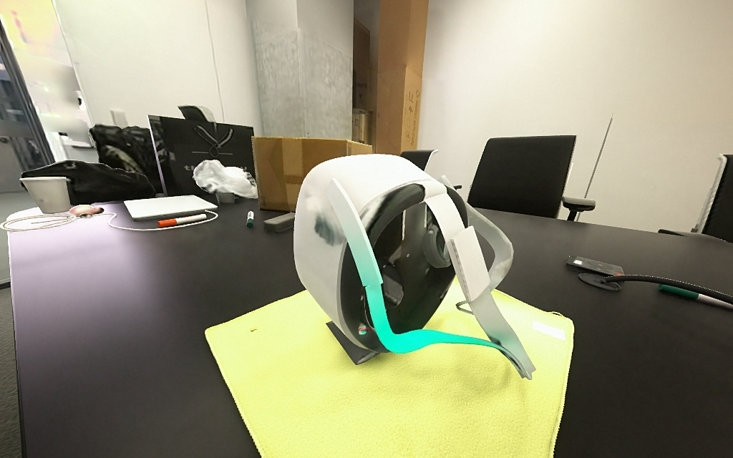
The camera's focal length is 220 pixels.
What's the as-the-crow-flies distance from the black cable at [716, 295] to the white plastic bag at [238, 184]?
126.0cm.

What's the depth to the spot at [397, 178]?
20.5cm.

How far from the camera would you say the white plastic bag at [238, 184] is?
95.5cm.

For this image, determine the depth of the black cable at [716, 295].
32.0cm.

